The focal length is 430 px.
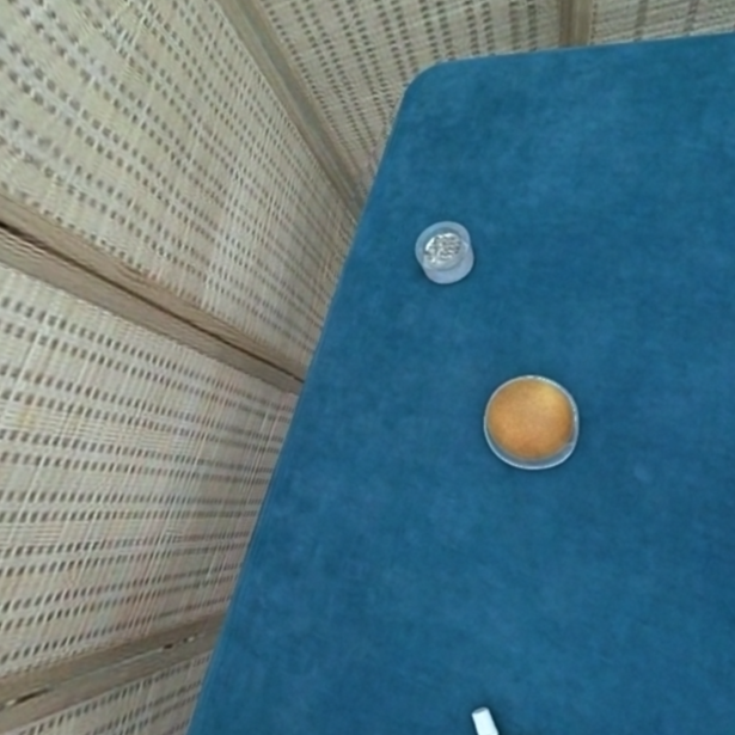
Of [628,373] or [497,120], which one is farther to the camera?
[497,120]

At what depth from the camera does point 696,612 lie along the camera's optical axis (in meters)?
0.336

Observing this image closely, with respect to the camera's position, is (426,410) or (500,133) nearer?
(426,410)

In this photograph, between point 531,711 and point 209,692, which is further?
point 209,692

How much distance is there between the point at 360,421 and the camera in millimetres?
488

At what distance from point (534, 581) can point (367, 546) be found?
0.528 ft

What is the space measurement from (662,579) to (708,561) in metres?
0.037

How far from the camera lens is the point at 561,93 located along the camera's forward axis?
1.711 feet

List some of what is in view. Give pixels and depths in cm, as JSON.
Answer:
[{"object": "brown bread bun", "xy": [528, 416], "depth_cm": 37.7}]

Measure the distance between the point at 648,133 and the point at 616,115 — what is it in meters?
0.043

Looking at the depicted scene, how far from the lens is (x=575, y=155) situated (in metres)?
0.490

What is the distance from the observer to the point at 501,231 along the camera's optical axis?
0.495 metres

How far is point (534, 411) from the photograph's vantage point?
377 millimetres

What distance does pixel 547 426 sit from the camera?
1.222 feet

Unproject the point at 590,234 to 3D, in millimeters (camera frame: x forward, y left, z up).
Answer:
(457, -237, 140)

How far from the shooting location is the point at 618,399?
1.315 feet

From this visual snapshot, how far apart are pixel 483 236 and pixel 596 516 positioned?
12.46 inches

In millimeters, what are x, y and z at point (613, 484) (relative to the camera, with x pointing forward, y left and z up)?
(382, -219, -104)
